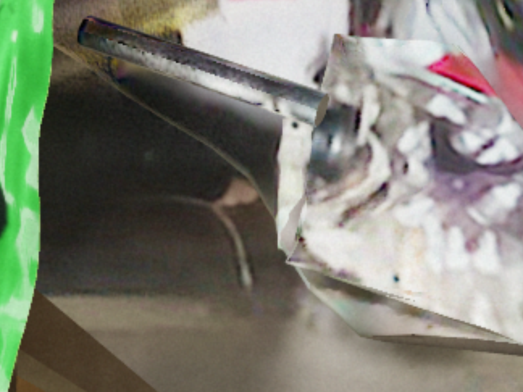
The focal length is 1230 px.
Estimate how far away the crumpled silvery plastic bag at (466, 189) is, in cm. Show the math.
True size ≈ 16.4 cm
Endpoints: (425, 311), (499, 96)
Size in the image = √((499 − 425)² + (311 − 96)²) = 227 px
Distance from the camera = focal length × true size / size in the image = 1230 × 16.4 / 227 = 88.9 cm
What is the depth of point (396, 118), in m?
0.90
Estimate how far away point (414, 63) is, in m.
0.91
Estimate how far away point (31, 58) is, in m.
0.32
